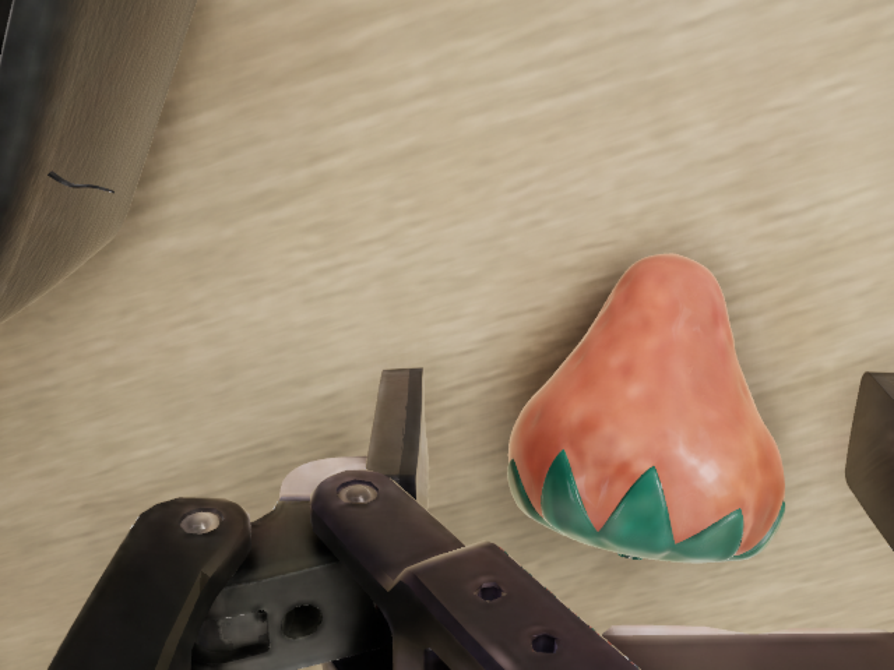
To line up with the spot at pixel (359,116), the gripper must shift left.
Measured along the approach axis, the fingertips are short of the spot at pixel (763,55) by 0.8 centimeters.
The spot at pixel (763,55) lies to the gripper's right.
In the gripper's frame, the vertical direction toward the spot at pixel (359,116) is up.
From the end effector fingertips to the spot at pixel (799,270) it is 3.8 centimeters.
